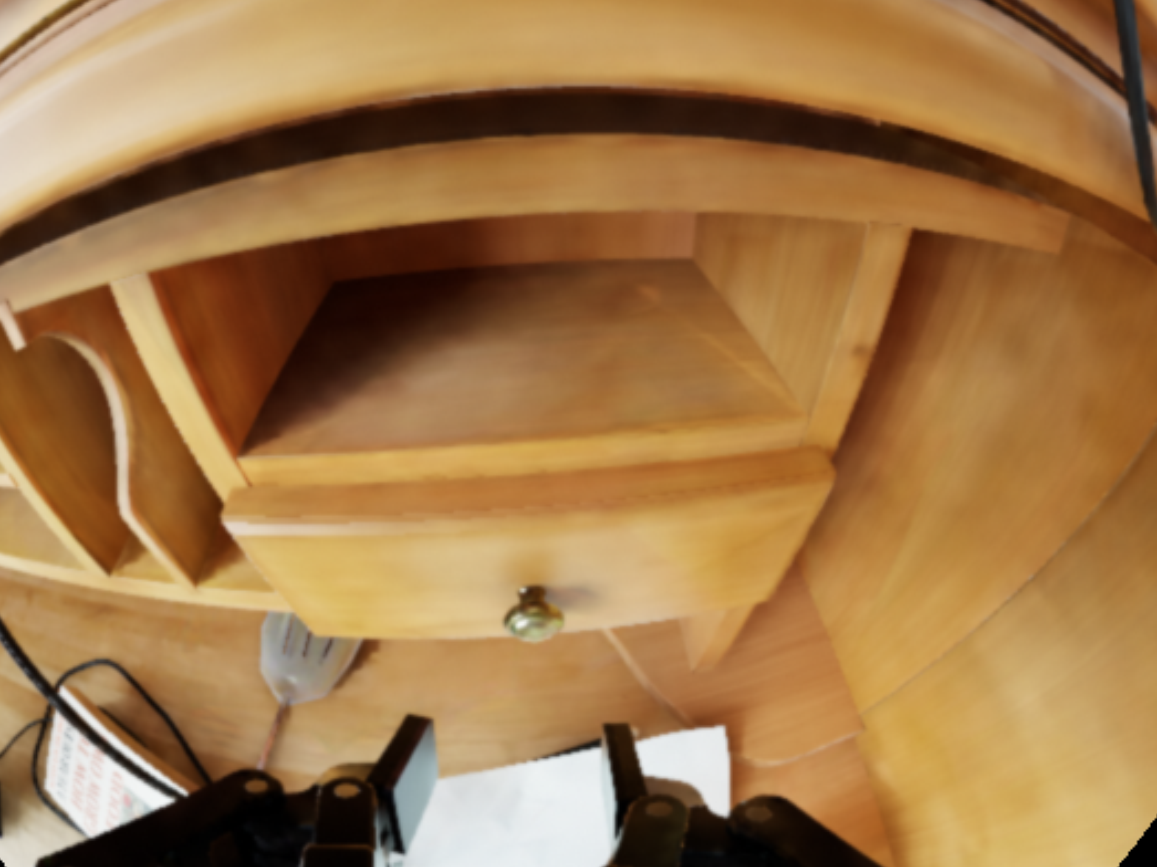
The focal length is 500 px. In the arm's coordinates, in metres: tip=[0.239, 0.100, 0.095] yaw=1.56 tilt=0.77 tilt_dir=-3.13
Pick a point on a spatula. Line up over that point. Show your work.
Spatula: pixel (288, 675)
Spot straight below the gripper: (544, 799)
Error right in the picture: about -0.193 m
Error up in the picture: about 0.070 m
Picture right, in the arm's axes = (cos(yaw), sin(yaw)) = (cos(1.56), sin(1.56)) = (0.011, 1.000)
Picture up, in the arm's axes = (-sin(yaw), cos(yaw)) = (-1.000, 0.011)
Move = error right * picture right + error up * picture up = -0.193 * (0.011, 1.000) + 0.070 * (-1.000, 0.011) = (-0.072, -0.192) m
New position = tip + move = (0.239, 0.100) + (-0.072, -0.192) = (0.167, -0.092) m
Distance to move = sqrt((-0.072)^2 + (-0.192)^2) = 0.205 m
Lined up before the move (within 0.02 m)? 0.205 >= 0.02, so no
